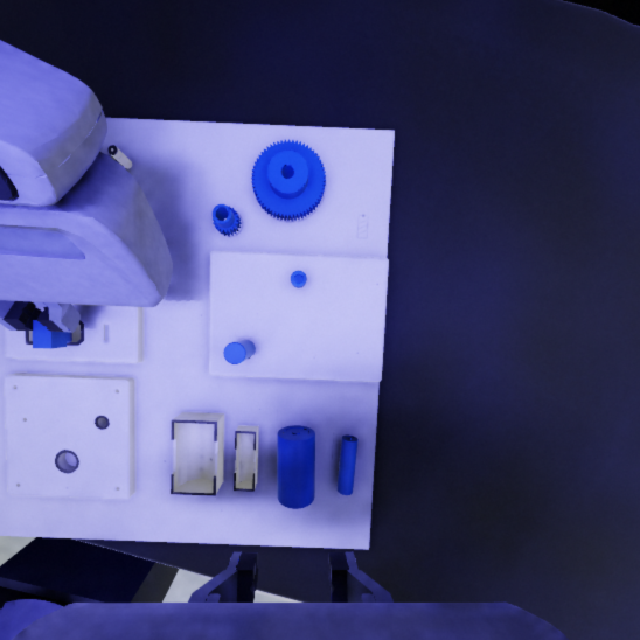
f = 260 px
> Should the TCP slide left or right to align with the blue peg at pixel [241, 347]?
left
> Verify: TCP axis passes within 0.02 meters of the thin blue rod at pixel [343, 470]. Answer yes or no.
no
> What direction, left or right, puts the gripper in line with the surface at [557, 174]?
right
> How far is the large blue cylinder at pixel [290, 466] from where the fingertips are in m?
0.064 meters
> Can you confirm the surface at [210, 356] lies to the right of the end effector? Answer yes or no.
no
> Is the surface at [506, 495] sitting left or right of the fingertips?
right
